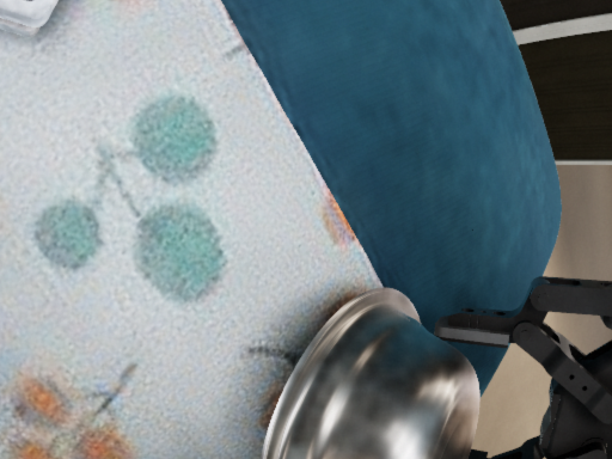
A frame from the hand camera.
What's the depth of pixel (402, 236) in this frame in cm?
The depth is 20.4 cm.
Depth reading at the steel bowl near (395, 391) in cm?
The depth is 12.6 cm.
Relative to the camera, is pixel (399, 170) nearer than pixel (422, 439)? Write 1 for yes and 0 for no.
0
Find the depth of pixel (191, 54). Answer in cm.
That's 13.3 cm.
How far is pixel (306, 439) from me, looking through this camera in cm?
It's about 12.2 cm away.
